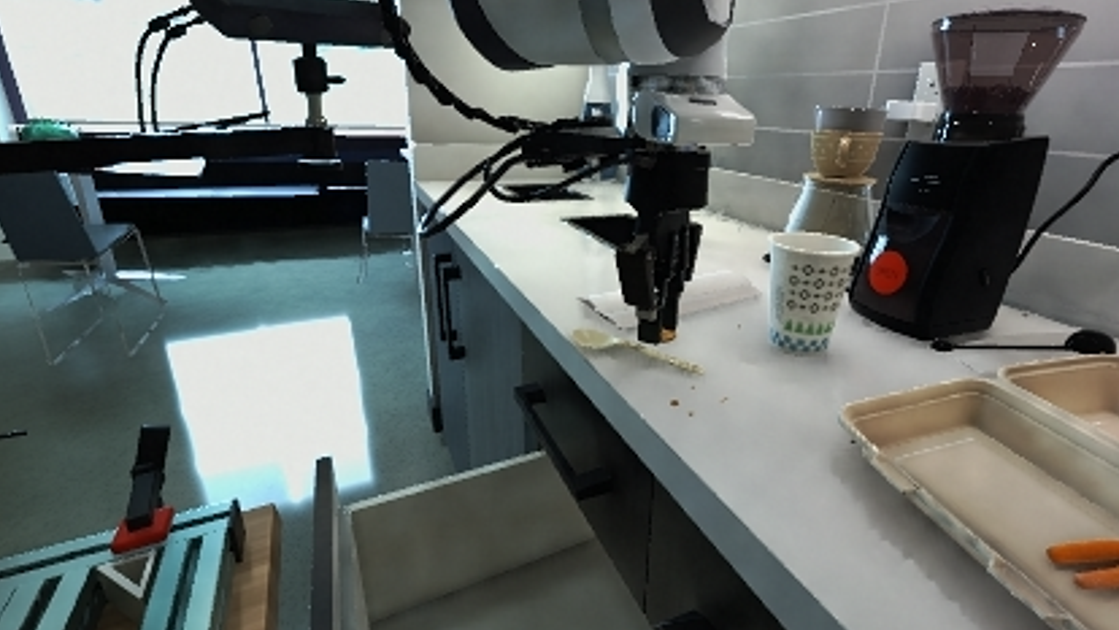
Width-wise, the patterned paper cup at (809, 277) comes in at 6.8 cm.
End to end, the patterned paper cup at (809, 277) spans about 13.4 cm.
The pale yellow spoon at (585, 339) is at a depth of 54.7 cm.
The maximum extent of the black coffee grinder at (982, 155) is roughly 24.7 cm.
